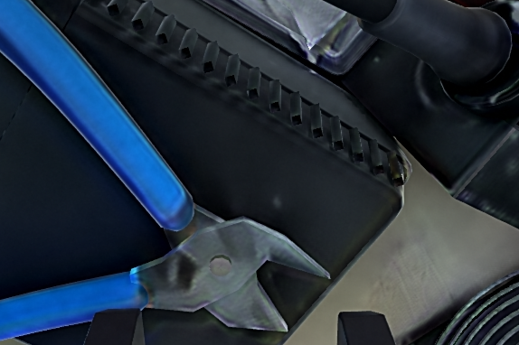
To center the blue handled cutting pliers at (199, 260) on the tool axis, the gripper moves 10mm to the left and 11mm down.
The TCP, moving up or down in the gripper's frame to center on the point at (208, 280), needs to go 17mm down.
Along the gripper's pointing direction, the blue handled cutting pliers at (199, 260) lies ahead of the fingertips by 43mm.
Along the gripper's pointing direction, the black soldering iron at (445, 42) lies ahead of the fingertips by 62mm.
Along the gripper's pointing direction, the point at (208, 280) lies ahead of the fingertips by 43mm.
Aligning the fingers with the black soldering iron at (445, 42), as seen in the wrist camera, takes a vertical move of 43mm up.
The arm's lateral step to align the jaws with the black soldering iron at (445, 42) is 54mm to the right.
